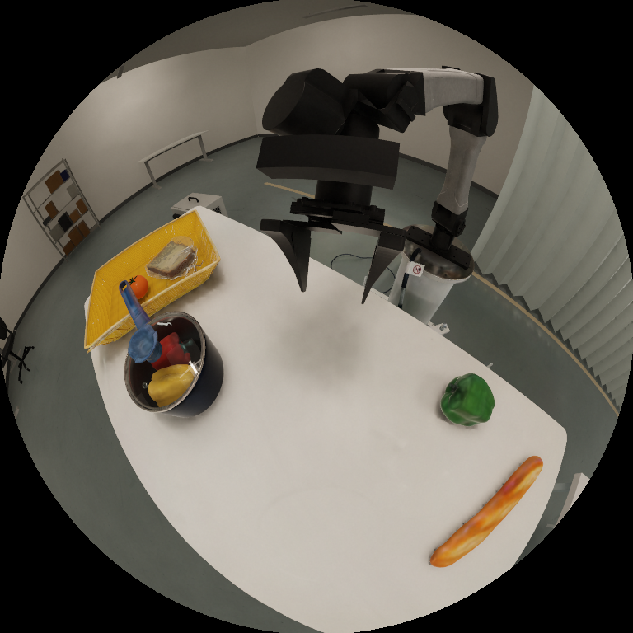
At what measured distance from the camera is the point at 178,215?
139.0 centimetres

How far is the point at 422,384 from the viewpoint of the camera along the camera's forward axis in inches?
13.00

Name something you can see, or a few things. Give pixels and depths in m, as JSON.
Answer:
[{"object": "green bell pepper", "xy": [473, 400], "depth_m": 0.245}, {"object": "dark blue pot", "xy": [208, 383], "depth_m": 0.290}, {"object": "clear glass pot lid", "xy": [160, 377], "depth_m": 0.245}, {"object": "bread slice", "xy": [180, 258], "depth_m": 0.471}]

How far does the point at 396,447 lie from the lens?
27.9 centimetres

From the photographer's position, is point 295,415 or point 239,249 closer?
point 295,415

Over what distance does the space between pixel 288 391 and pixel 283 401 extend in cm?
1.9

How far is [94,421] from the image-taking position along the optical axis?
0.880 m

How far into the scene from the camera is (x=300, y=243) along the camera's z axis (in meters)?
0.232

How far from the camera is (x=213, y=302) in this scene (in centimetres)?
44.0

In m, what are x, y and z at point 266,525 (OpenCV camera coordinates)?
(-0.075, 0.312, 0.216)

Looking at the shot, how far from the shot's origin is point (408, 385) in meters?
0.332

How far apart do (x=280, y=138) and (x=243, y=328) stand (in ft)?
1.130

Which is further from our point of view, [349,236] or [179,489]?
[349,236]

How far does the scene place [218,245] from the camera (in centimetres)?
55.0

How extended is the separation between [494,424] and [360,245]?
5.132 feet

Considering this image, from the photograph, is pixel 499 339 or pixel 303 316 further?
pixel 499 339

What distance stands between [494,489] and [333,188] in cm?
51.4

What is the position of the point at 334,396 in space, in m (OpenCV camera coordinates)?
(0.028, 0.126, 0.330)
